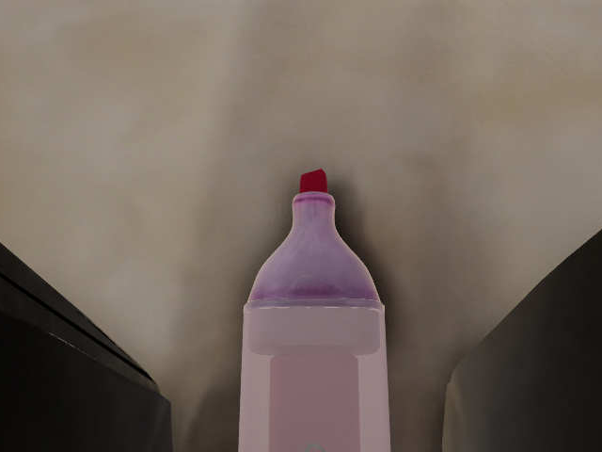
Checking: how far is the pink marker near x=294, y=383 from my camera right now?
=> Approx. 9.3 centimeters
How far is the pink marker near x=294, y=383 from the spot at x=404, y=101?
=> Approx. 6.3 centimeters
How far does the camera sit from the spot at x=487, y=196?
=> Approx. 11.9 centimeters
